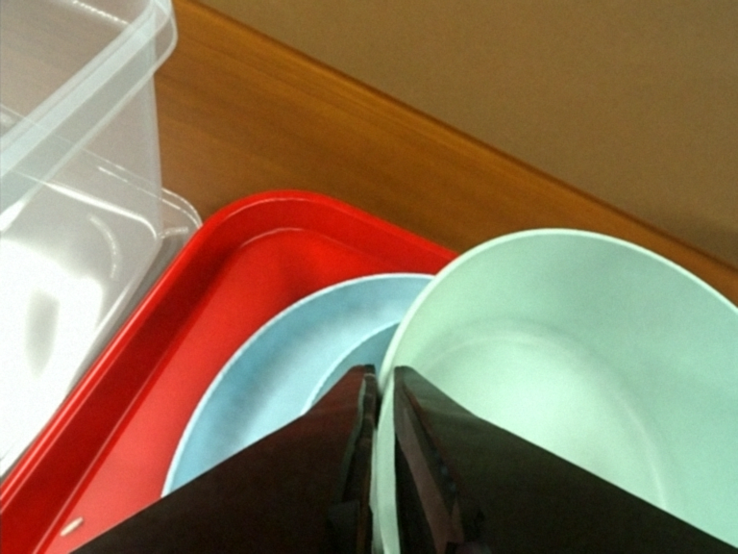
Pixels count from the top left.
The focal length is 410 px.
Question: Report the depth value at the surface at column 663, row 472. No need to be exact.
Answer: roughly 13 centimetres

Question: Distance of the surface at column 708, row 178 from the lens? No need to be exact.
Answer: roughly 25 centimetres

Question: From the camera's point of view, is the surface at column 513, row 35 or the surface at column 392, row 81 farther away?
Answer: the surface at column 392, row 81

Question: Give the range difference of the surface at column 659, row 176 relative to the surface at column 732, row 511. No need to be exact.
Answer: roughly 15 centimetres

Question: Say the depth of the surface at column 513, row 189. No need to be exact.
Answer: roughly 27 centimetres

Question: Not the pixel distance, the real one: how far is the surface at column 513, row 189 from the surface at column 513, row 35? No need to be exact.
Answer: roughly 9 centimetres

Question: how far away is the surface at column 732, row 511 from the surface at column 663, row 472
No need to be exact.
Answer: roughly 2 centimetres

